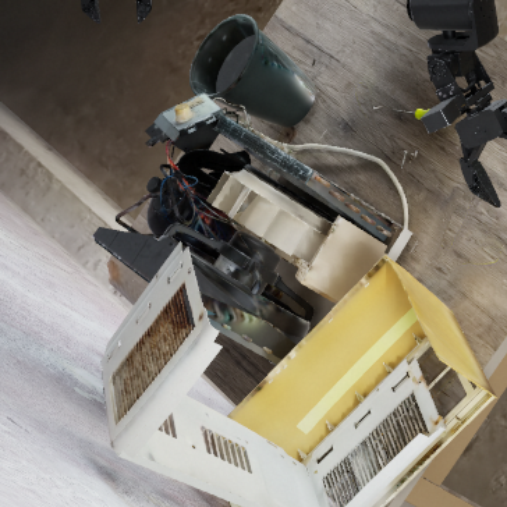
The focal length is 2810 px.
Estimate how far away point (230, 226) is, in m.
4.93
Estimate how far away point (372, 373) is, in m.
4.69
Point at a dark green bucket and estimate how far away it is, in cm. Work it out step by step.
Location: (217, 63)
Endpoints: (199, 46), (315, 90)
Size in pixels = sqrt((315 - 199)^2 + (90 - 46)^2) = 124 px
True size: about 22.6 cm
Distance = focal length * true size / size in pixels = 2810 * 22.6 / 124 = 512.1 cm
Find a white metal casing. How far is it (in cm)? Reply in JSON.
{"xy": [172, 350], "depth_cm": 424.5}
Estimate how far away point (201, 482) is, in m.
4.40
